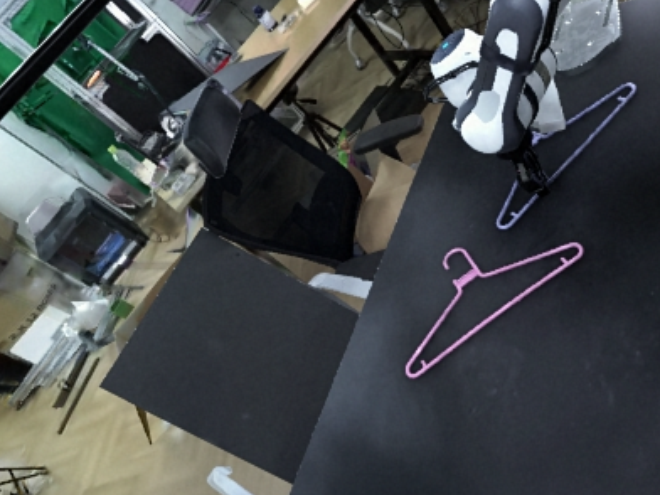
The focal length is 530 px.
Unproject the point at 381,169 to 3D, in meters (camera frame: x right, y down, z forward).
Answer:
(0.173, -0.263, 1.772)

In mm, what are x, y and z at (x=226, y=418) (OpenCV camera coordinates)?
(-245, 407, 1286)

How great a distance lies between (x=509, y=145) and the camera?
0.726 m

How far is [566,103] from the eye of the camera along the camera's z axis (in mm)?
1104

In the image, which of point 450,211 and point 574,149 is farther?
point 450,211

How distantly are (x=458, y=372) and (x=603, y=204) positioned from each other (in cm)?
39.2

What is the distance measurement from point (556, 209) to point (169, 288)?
914mm

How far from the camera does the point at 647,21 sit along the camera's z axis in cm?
108.2

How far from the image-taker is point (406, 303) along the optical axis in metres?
1.085

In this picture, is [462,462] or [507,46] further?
[462,462]

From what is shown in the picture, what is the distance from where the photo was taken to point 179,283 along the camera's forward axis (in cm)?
134.2

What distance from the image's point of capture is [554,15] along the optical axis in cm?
55.2

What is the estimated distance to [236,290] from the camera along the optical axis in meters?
1.366

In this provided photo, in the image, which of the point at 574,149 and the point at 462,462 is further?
the point at 574,149

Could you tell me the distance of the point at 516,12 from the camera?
22.18 inches

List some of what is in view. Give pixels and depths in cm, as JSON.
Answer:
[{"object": "office chair", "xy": [258, 184], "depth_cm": 155.3}, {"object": "pink hanger", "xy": [473, 271], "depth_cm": 100.9}]

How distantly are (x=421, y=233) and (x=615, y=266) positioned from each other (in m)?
0.435

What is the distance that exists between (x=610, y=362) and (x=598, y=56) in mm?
694
